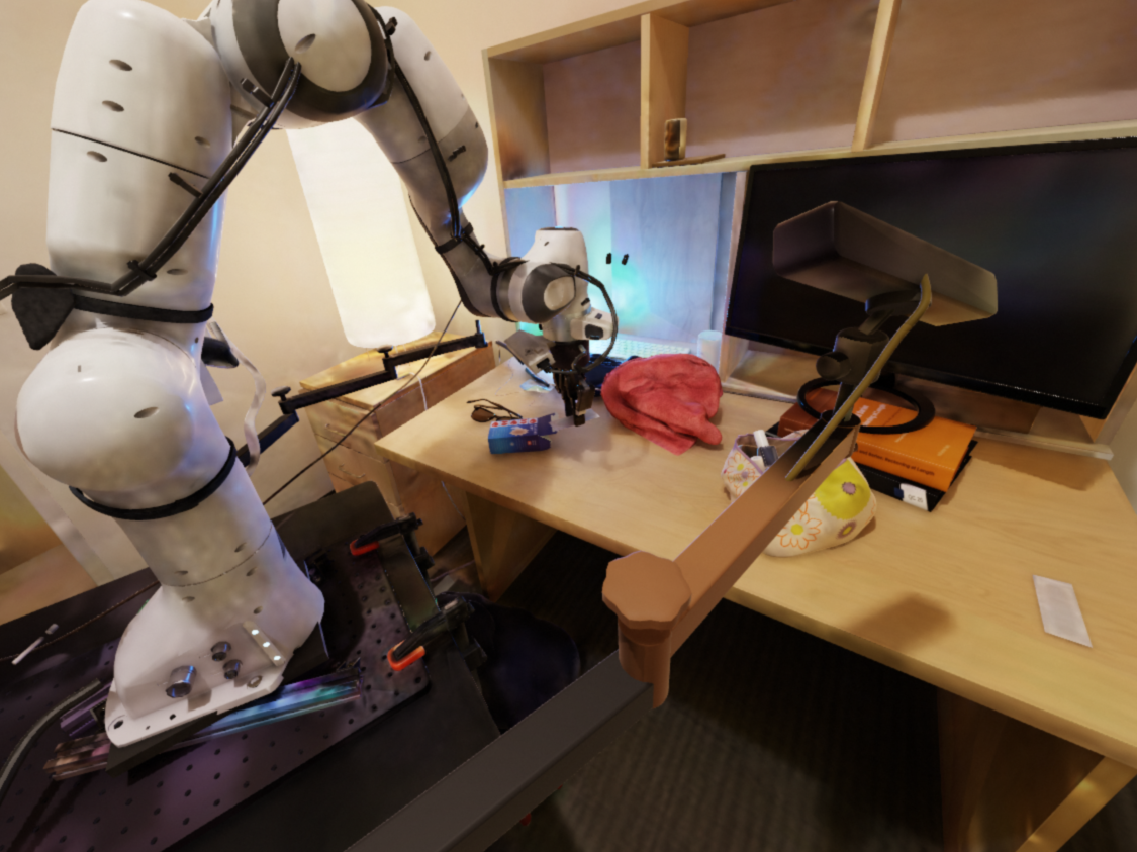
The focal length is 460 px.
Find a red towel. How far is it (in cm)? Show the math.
Location: (674, 409)
Endpoints: (604, 404), (718, 404)
Span in the image = 718 - 604 = 114 px
Physical span ≈ 23.1 cm
Distance = focal length · physical span / span in the image = 460 · 23.1 / 114 = 93.2 cm
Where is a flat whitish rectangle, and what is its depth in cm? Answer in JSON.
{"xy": [1061, 622], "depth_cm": 52.8}
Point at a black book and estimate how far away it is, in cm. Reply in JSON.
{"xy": [889, 483], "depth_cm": 72.1}
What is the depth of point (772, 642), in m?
1.30
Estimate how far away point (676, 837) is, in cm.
95.9
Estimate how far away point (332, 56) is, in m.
0.34
